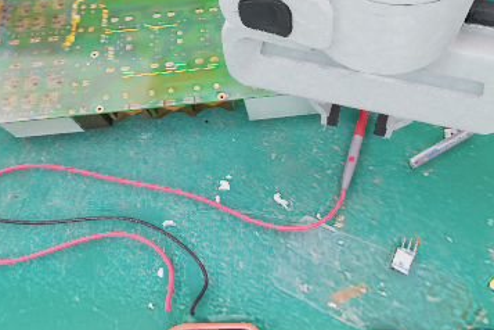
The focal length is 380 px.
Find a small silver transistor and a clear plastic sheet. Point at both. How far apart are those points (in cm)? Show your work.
Small silver transistor: at (401, 259), depth ≈ 32.4 cm
Clear plastic sheet: at (334, 272), depth ≈ 32.8 cm
Difference across the image ≈ 5.8 cm
Depth difference = 32.8 - 32.4 = 0.4 cm
Distance = √(difference across the image² + depth difference²) = √(5.8² + 0.4²) = 5.8 cm
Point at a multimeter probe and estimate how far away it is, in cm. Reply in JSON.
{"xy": [356, 150], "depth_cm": 35.5}
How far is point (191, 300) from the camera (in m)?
0.328
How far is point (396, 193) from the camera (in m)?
0.351
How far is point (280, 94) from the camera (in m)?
0.344
